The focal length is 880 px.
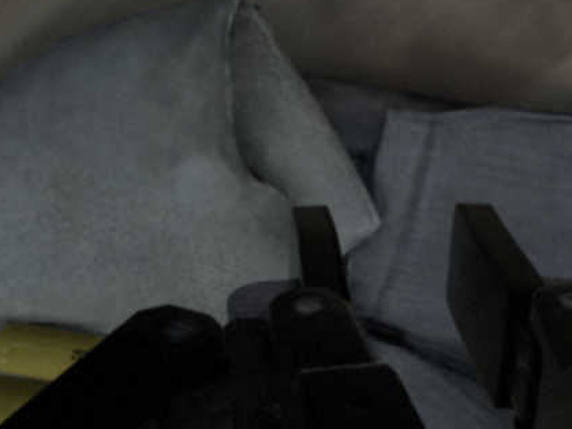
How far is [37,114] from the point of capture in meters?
0.217

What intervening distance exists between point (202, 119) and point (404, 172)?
0.218ft

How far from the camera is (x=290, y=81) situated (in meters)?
0.220

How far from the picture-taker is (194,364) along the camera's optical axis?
0.115m

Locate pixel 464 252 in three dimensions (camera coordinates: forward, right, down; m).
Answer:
(0.159, 0.032, 0.007)

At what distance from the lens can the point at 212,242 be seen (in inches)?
8.21

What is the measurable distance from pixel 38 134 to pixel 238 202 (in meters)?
0.054

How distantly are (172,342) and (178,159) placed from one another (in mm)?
88

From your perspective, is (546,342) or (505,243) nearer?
(546,342)

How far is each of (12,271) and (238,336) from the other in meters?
0.123

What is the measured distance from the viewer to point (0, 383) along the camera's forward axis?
259mm

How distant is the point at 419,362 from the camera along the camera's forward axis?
0.256 m

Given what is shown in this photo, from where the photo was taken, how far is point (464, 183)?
24.3cm

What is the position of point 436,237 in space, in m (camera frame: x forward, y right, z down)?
(0.245, 0.041, 0.006)

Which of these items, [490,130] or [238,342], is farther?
[490,130]

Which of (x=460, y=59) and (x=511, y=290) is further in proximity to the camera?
(x=460, y=59)

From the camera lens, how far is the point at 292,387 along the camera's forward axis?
106 millimetres

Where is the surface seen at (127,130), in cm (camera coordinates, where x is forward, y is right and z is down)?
(20.4, -3.7, -2.0)

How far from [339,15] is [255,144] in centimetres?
5.2

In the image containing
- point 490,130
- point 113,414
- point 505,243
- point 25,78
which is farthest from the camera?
point 490,130

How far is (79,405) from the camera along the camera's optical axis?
0.103m

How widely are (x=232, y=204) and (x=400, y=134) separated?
0.185 feet

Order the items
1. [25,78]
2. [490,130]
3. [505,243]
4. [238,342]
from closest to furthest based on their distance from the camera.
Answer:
1. [238,342]
2. [505,243]
3. [25,78]
4. [490,130]
